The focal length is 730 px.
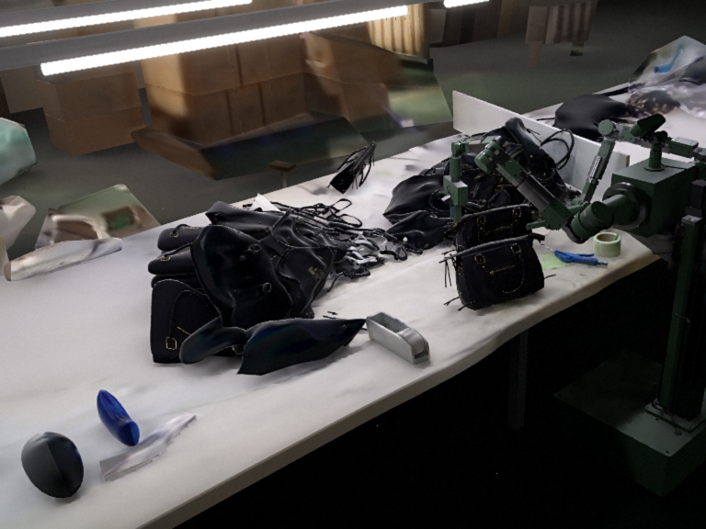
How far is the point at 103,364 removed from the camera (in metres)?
2.44

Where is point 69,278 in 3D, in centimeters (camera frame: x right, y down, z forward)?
(-120.1, 6.0, 307.4)

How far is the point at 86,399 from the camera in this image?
2.26 m

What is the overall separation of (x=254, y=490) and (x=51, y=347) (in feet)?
3.18

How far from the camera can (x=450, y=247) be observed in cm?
311.9

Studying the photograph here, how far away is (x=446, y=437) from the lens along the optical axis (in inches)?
123.07

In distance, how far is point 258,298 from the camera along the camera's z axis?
2485 millimetres

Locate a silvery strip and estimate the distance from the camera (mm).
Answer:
(152, 449), 1994 mm

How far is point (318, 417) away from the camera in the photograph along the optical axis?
2107 mm

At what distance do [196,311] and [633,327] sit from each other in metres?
2.44

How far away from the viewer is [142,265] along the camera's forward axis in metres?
3.15

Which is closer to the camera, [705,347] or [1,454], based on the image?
[1,454]

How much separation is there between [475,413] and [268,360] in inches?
52.96

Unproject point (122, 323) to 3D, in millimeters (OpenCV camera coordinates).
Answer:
(-853, 220, 2689)

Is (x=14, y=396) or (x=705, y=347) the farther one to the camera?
(x=705, y=347)

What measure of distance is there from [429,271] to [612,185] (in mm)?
772

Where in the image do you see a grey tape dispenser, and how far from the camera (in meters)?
[376,323], 2.383 meters

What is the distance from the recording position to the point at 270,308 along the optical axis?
2504 millimetres

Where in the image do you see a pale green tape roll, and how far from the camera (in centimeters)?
[605,239], 300.6 centimeters

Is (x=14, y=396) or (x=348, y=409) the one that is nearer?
(x=348, y=409)
